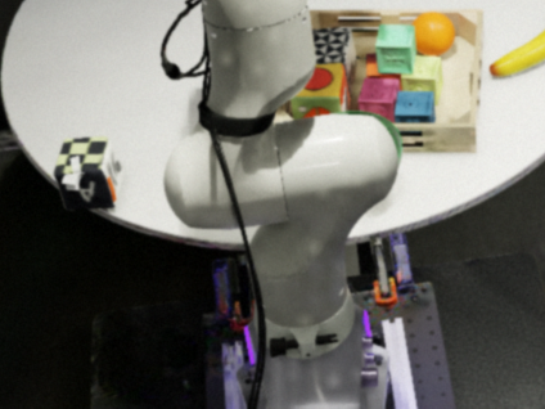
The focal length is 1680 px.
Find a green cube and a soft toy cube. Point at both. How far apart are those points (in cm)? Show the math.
Green cube: pixel (392, 43), depth ≈ 251.8 cm
Soft toy cube: pixel (91, 172), depth ≈ 239.7 cm
Gap across the image ≈ 47.2 cm
Depth gap = 251.8 − 239.7 = 12.1 cm
Straight-line distance = √(gap across the image² + depth gap²) = √(47.2² + 12.1²) = 48.7 cm
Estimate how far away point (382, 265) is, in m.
2.194
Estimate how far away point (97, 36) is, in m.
2.768
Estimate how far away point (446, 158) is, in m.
2.476
